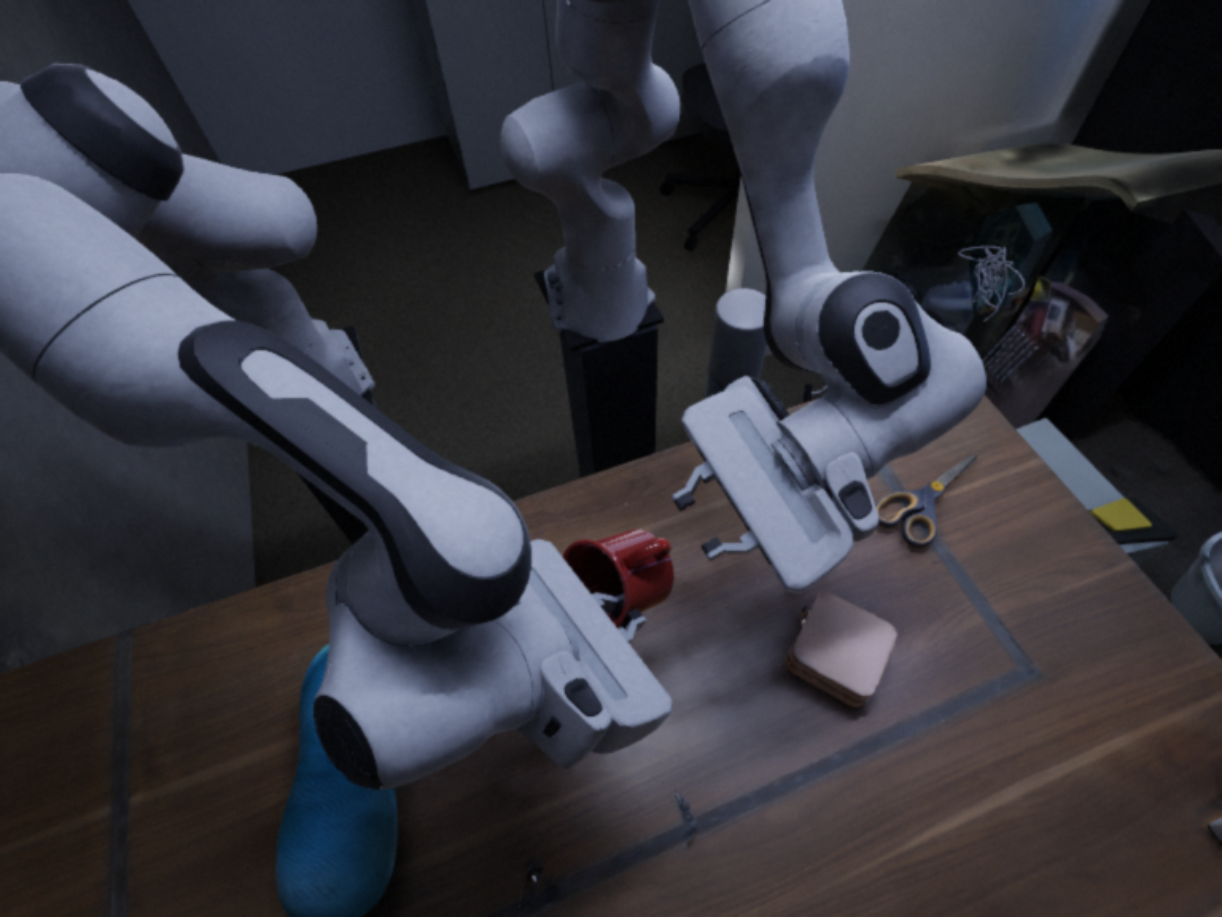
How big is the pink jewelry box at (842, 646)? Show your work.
True size ≈ 10.7 cm
Endpoints: (821, 689), (862, 608)
Apparent size = √((862 − 821)² + (689 − 608)²) = 91 px
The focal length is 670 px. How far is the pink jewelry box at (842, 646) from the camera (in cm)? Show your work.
Depth = focal length × true size ÷ apparent size = 670 × 10.7 ÷ 91 = 78.8 cm
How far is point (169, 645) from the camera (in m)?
0.866
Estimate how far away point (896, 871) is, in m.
0.696
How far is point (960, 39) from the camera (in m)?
1.566
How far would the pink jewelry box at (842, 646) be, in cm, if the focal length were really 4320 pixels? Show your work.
Depth = focal length × true size ÷ apparent size = 4320 × 10.7 ÷ 91 = 508.0 cm
